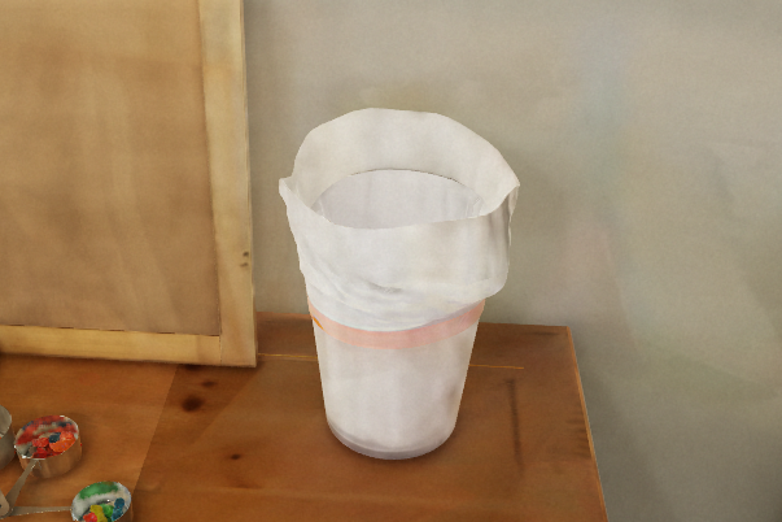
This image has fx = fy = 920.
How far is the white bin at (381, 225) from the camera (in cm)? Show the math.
Physical size ≈ 36.9 cm
Opposite edges: (383, 109), (450, 433)
Size in the image = √((450 - 383)² + (433 - 109)²) = 331 px
Distance = focal length × physical size / size in the image = 920 × 36.9 / 331 = 102.6 cm
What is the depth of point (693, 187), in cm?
113.5
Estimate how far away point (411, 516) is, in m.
0.978
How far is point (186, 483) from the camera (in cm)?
101.7
